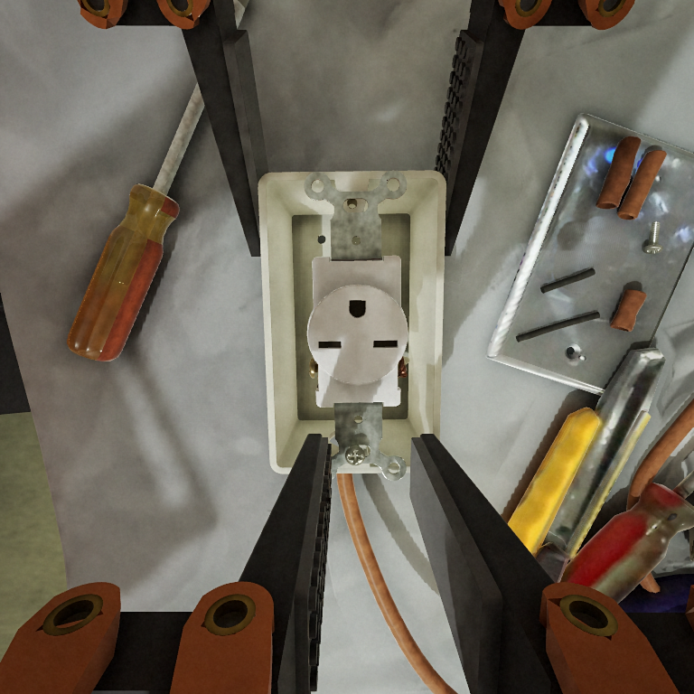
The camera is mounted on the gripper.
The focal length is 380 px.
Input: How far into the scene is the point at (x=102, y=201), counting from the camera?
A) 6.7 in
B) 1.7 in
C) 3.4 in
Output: A
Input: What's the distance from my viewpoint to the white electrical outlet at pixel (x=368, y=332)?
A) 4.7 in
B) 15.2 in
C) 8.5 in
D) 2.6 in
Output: A
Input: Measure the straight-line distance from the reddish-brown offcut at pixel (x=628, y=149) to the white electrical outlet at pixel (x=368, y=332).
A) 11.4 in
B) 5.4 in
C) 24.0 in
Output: B
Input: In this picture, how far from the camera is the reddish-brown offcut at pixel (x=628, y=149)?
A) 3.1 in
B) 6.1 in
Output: B
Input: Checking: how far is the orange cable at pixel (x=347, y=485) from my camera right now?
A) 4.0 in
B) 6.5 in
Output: B
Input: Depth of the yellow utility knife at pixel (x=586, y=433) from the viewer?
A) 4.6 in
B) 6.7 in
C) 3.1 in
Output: B
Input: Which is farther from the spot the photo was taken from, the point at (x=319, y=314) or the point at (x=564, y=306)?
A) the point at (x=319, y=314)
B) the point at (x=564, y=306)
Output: B
